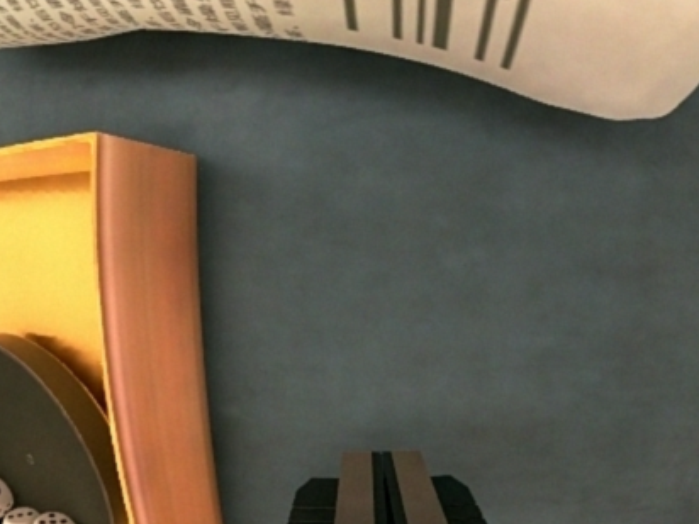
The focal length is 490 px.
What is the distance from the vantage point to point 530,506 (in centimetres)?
10.8

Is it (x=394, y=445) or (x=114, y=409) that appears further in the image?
(x=394, y=445)

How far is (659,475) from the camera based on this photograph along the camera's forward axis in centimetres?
10.2

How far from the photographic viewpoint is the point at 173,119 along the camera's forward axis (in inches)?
4.50

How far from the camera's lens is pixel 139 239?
0.295ft

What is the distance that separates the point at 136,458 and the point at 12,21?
92 millimetres

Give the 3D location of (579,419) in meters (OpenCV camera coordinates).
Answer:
(0.054, 0.038, 0.104)

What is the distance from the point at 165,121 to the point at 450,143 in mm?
70

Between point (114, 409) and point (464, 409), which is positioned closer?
point (114, 409)

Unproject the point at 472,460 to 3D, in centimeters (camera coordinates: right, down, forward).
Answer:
(2.9, 4.8, 10.9)

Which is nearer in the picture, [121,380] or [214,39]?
[121,380]

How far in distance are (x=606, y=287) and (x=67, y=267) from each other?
138 millimetres

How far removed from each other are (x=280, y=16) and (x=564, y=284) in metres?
0.08

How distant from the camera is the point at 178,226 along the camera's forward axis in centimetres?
10.6

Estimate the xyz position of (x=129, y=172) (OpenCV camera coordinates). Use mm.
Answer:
(-42, -17, 86)

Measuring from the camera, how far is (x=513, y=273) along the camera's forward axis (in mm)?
104

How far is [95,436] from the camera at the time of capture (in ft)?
0.35

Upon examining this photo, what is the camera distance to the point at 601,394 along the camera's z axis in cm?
10.3

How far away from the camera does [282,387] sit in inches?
4.54

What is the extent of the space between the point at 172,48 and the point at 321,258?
2.64 inches

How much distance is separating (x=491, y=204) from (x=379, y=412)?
0.178 feet
